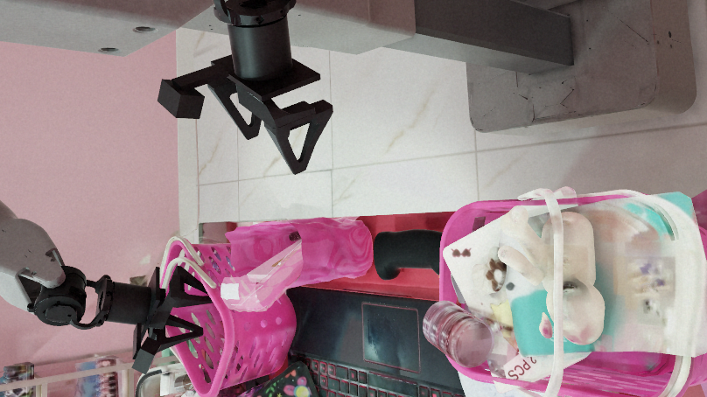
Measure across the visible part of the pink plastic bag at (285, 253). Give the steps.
True size ≈ 21.2 cm
Endpoints: (230, 259), (372, 245)
Size in pixels = √((372 - 230)² + (259 - 245)²) = 143 px
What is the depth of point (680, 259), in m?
0.472
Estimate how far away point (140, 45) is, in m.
0.941
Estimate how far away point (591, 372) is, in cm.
61.1
